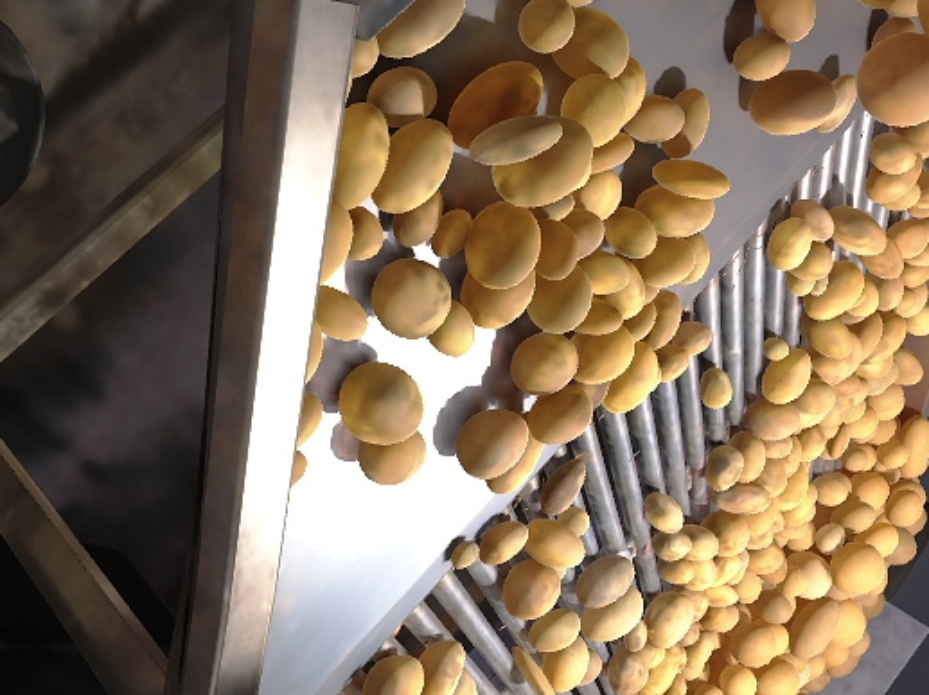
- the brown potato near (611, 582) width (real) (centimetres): 3.7
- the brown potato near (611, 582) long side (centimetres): 5.7
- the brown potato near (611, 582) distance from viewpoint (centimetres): 75.5
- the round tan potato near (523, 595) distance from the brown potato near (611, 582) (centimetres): 14.3
